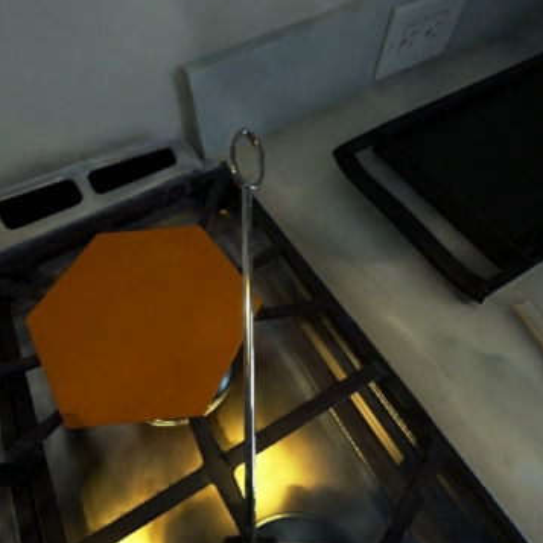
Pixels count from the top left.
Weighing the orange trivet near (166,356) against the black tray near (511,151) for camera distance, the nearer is the orange trivet.
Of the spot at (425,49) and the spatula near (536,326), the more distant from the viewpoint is the spot at (425,49).
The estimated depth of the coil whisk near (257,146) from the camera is 11 cm.
